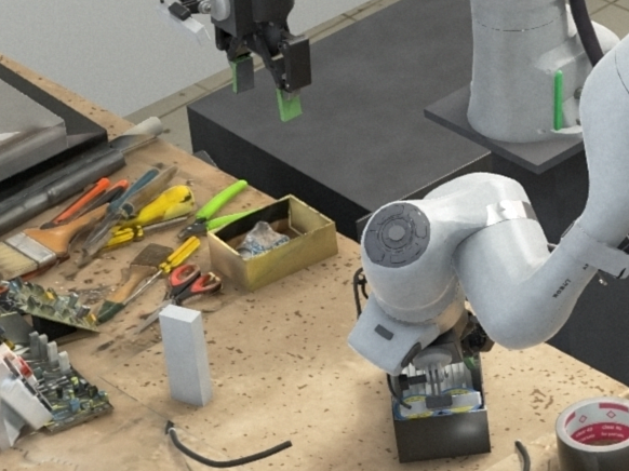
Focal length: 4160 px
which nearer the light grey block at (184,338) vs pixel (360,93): the light grey block at (184,338)
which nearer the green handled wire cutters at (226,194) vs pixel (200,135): the green handled wire cutters at (226,194)
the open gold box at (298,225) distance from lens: 475 centimetres
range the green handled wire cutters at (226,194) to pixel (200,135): 84 centimetres
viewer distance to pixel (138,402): 450 centimetres
